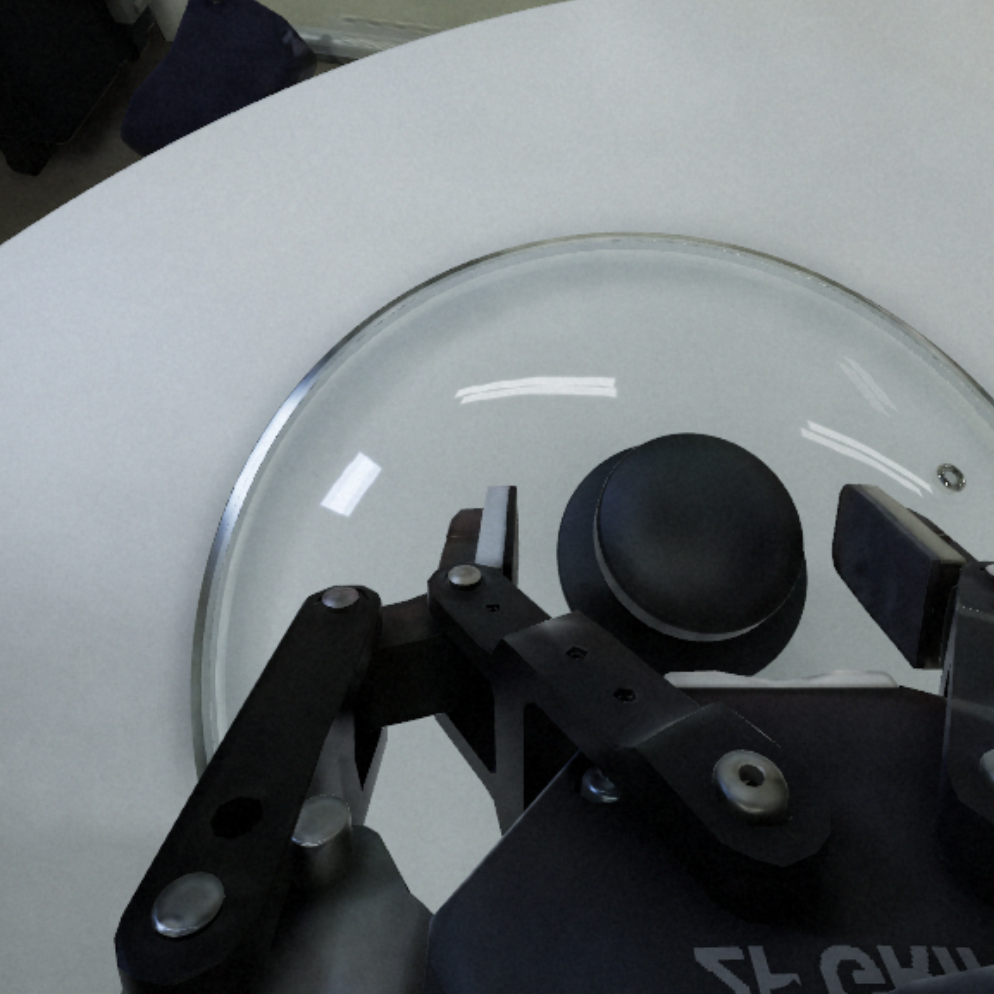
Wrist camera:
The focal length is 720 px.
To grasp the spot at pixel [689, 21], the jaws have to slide right.
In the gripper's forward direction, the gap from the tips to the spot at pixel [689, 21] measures 22 centimetres.
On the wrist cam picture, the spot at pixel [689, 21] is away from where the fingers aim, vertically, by 15 centimetres up.
